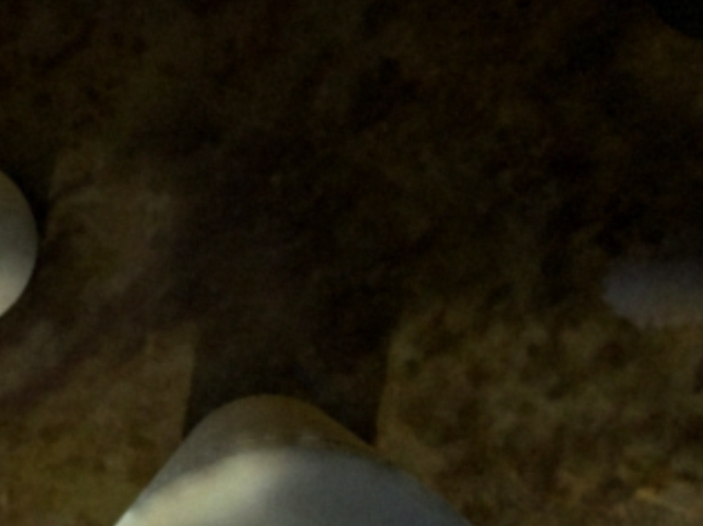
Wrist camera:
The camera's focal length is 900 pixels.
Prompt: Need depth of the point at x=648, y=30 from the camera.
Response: Roughly 281 mm

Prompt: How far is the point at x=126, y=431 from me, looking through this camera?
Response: Roughly 253 mm

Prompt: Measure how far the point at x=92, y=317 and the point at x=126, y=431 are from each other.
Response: Roughly 34 mm

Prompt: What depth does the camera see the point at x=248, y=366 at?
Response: Roughly 259 mm

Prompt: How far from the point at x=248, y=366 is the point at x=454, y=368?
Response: Roughly 60 mm

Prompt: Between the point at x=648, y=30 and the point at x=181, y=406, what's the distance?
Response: Roughly 180 mm

